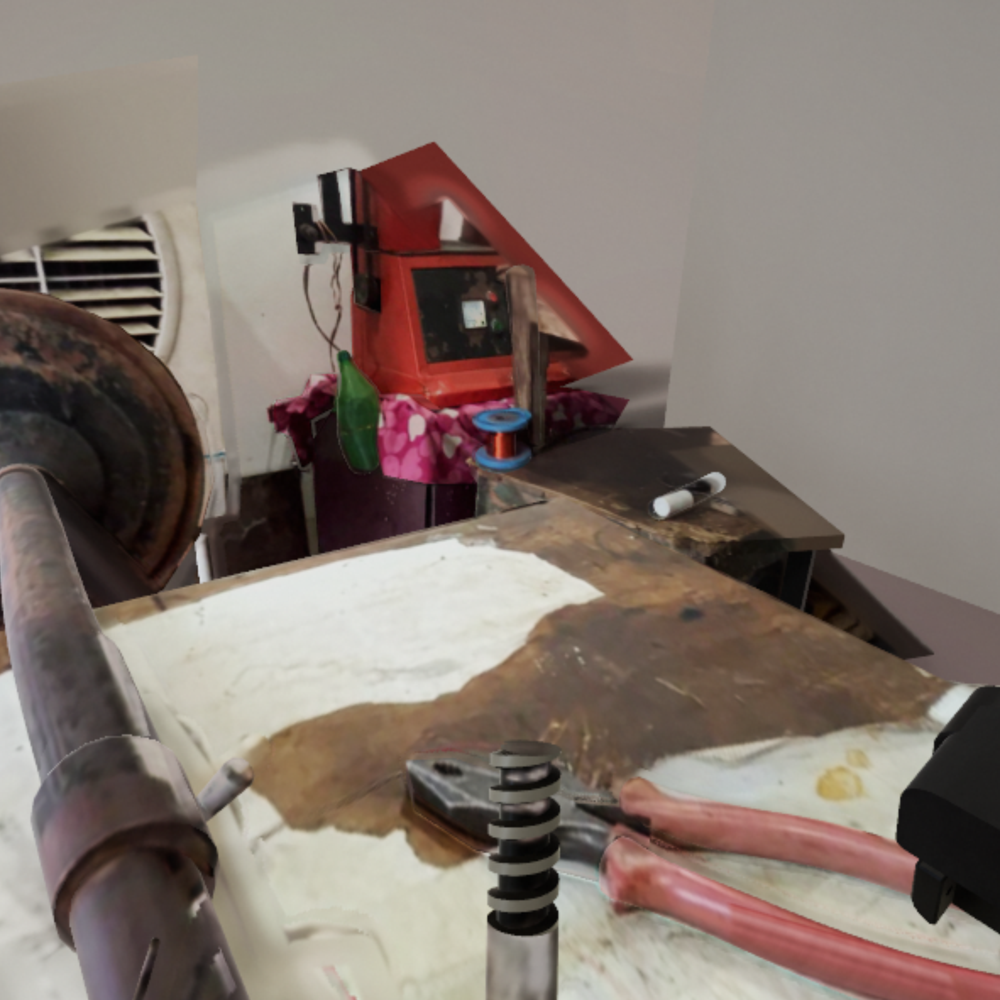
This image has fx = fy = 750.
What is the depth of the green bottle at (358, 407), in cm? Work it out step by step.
Actual size ≈ 26.8 cm
Edge pixels: (358, 367), (358, 473)
Size in the image = 473 − 367 = 106 px
Distance from the camera = focal length × actual size ÷ size in the image = 750 × 26.8 ÷ 106 = 189.6 cm
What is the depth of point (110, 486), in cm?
83.1
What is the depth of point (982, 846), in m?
0.12
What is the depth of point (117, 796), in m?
0.24
